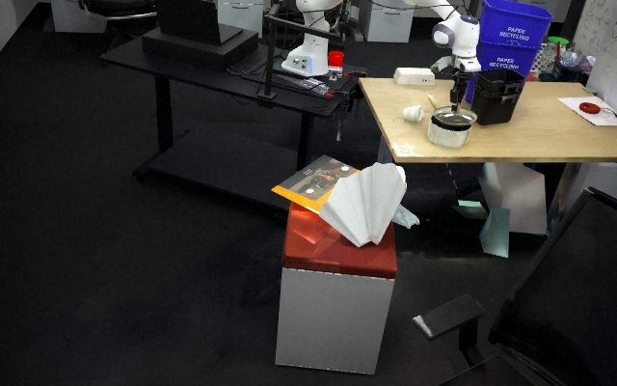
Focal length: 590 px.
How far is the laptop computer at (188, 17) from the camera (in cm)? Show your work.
Physical size ~ 43.7 cm
Opposite edges: (156, 10), (242, 30)
Size in the image = sqrt((242 - 156)**2 + (30 - 10)**2) = 88 px
Depth = focal length * physical size / size in the image = 590 * 43.7 / 88 = 293.0 cm
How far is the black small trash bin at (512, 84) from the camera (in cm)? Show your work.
Physical size ~ 19.8 cm
Opposite edges: (476, 81), (525, 81)
Size in the image = 525 - 476 = 49 px
Depth = focal length * physical size / size in the image = 590 * 19.8 / 49 = 238.4 cm
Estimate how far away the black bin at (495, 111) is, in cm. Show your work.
Physical size ~ 18.4 cm
Opposite edges: (471, 103), (514, 108)
Size in the image = sqrt((514 - 471)**2 + (108 - 103)**2) = 43 px
Depth = focal length * physical size / size in the image = 590 * 18.4 / 43 = 252.5 cm
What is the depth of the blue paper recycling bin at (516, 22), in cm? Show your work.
Physical size ~ 27.7 cm
Opposite edges: (480, 18), (547, 27)
Size in the image = sqrt((547 - 480)**2 + (27 - 18)**2) = 68 px
Depth = focal length * physical size / size in the image = 590 * 27.7 / 68 = 240.3 cm
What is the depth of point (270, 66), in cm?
257.8
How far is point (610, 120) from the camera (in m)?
2.690
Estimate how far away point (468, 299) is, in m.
1.852
